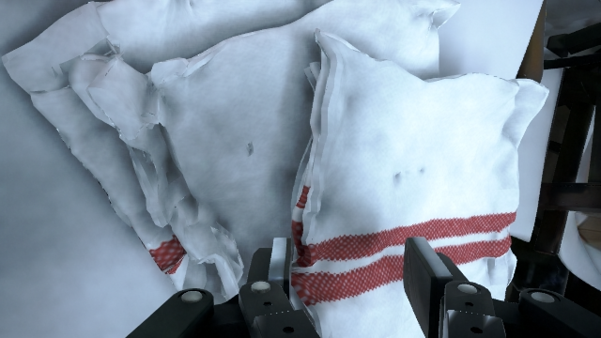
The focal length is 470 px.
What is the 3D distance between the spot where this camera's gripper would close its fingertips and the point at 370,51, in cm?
8.3

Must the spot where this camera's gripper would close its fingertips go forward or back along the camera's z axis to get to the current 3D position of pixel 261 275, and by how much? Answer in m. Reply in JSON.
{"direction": "back", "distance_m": 0.033}

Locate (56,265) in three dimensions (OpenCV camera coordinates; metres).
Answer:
(-0.085, 0.034, 0.164)

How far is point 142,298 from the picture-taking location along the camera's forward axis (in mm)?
183

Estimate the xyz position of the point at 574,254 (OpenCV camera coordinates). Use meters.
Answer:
(0.657, 0.206, 1.122)

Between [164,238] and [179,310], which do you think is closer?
[179,310]

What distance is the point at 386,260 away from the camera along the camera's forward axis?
0.20 metres

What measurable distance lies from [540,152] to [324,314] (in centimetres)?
90.6

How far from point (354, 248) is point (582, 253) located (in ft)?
3.91

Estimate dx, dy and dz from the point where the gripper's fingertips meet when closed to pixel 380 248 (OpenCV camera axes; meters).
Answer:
(0.016, -0.001, 0.017)

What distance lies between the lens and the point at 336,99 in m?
0.16

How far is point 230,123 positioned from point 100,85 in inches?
1.75

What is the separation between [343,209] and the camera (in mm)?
179

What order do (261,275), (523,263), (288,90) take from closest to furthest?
(261,275)
(288,90)
(523,263)

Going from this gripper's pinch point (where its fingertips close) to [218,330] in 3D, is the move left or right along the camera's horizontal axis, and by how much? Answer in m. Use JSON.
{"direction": "left", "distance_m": 0.039}

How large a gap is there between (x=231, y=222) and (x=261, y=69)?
0.07 m

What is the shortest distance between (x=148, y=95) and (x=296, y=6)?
0.07 meters

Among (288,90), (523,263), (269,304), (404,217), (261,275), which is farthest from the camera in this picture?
(523,263)

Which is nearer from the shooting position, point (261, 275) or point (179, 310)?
point (179, 310)

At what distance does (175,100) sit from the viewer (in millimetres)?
155

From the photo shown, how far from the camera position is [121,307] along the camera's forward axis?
0.18 m

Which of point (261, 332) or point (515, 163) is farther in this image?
point (515, 163)

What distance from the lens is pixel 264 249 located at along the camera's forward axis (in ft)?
0.55

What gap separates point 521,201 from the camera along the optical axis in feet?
2.99

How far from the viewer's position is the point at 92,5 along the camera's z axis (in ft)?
0.48

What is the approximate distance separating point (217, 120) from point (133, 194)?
4.1 cm

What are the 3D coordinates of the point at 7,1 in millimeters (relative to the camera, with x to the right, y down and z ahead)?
(-91, -52, 145)
